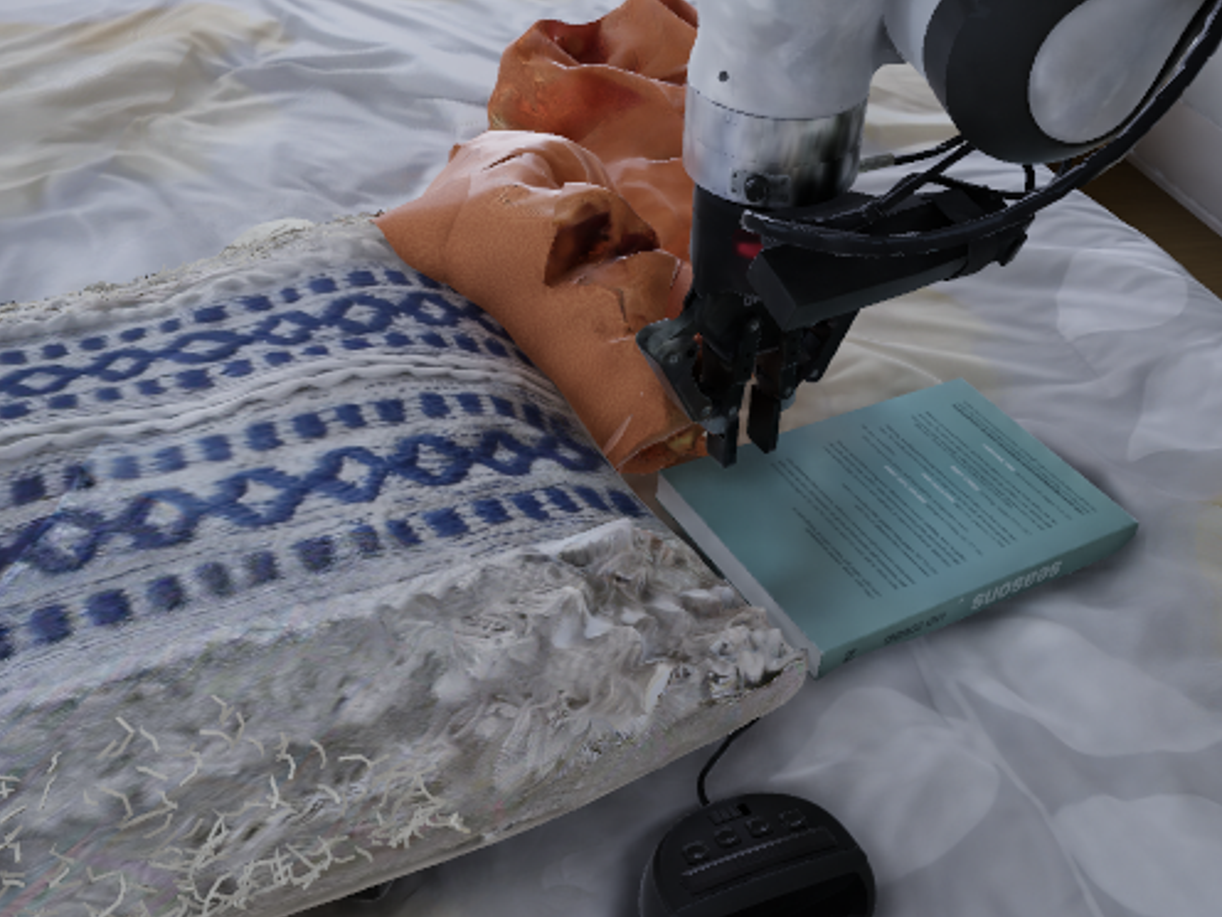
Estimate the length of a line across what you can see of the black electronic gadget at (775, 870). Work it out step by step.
True size ≈ 9.7 cm
Edges: (640, 915), (857, 843)
Size in the image = sqrt((857 - 640)^2 + (915 - 843)^2) = 229 px
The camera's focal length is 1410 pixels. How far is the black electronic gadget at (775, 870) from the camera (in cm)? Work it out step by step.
Depth = focal length * true size / size in the image = 1410 * 9.7 / 229 = 59.7 cm
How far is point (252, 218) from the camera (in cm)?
107.5
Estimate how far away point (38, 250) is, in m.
1.029
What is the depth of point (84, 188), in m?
1.086
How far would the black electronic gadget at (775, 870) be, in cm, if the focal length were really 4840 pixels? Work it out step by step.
Depth = focal length * true size / size in the image = 4840 * 9.7 / 229 = 205.0 cm
